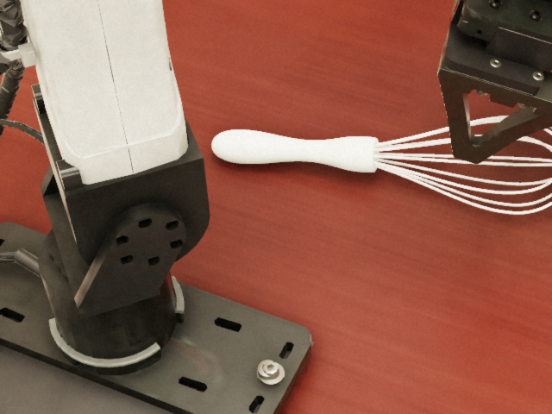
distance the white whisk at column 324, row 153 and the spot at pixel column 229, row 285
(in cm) 9.8 centimeters
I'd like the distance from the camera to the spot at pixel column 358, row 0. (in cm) 82.7 centimeters
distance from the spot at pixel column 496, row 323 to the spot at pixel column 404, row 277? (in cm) 5.7 centimeters
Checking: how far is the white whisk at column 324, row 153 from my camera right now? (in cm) 71.0 centimeters
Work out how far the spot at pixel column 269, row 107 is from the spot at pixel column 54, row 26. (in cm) 31.1 centimeters
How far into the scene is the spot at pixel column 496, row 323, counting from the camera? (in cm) 65.0 centimeters
